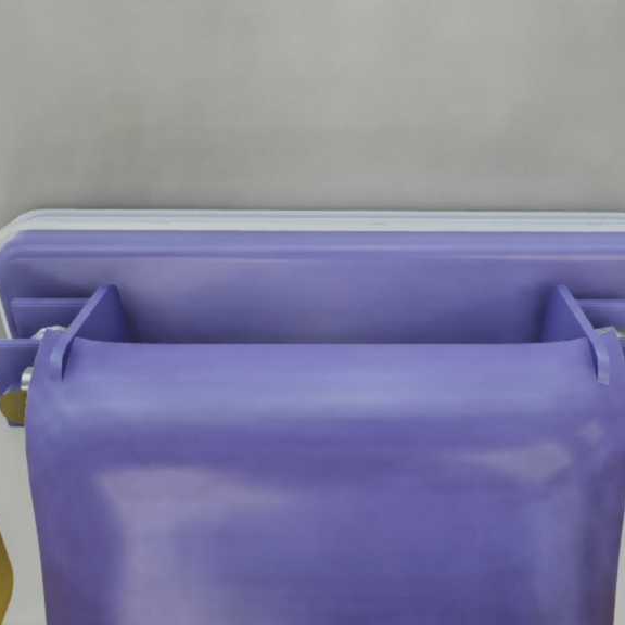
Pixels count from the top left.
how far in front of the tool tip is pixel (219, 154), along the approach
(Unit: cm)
2.8cm.
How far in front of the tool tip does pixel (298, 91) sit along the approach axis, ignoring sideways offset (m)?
0.027m.
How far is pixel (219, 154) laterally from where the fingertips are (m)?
Left: 0.016m.
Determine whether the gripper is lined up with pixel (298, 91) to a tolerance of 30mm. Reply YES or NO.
NO.
